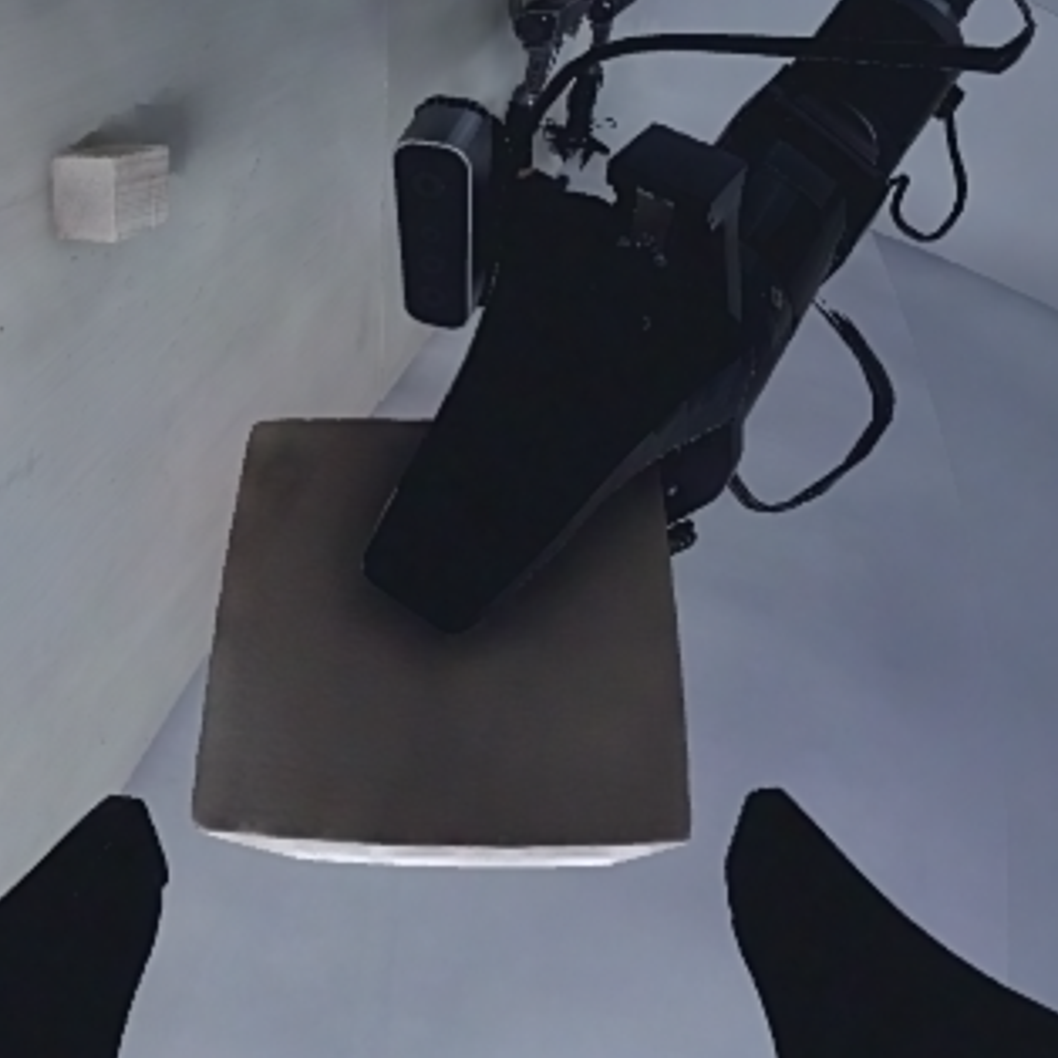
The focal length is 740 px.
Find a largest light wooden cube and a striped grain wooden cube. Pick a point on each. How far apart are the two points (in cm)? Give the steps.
Largest light wooden cube: at (325, 651), depth ≈ 12.0 cm
Striped grain wooden cube: at (102, 193), depth ≈ 33.7 cm
Offset in the image plane ≈ 26.9 cm
Depth offset = 33.7 - 12.0 = 21.7 cm
Straight-line distance = √(offset in the image plane² + depth offset²) = √(26.9² + 21.7²) = 34.6 cm
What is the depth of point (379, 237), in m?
0.828
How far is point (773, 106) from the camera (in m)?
0.215
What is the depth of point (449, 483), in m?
0.125
